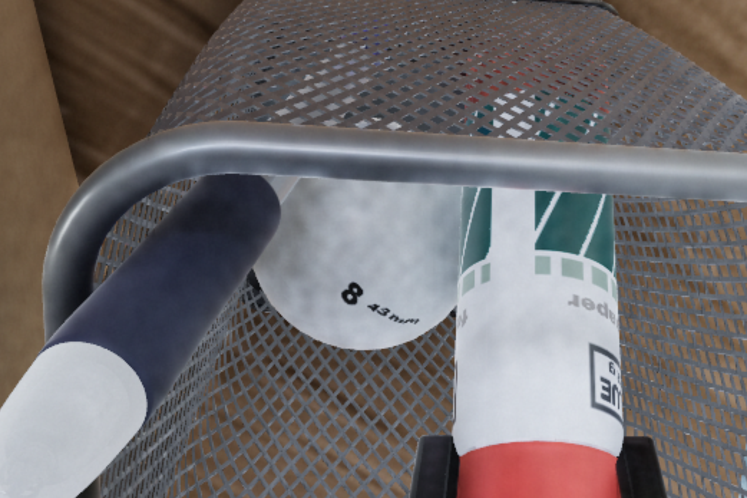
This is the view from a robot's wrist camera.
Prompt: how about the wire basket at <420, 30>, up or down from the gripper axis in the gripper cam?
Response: up

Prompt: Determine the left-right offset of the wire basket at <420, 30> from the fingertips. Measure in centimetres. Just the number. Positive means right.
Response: -1.7

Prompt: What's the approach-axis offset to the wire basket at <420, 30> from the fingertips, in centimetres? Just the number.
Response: 1.5

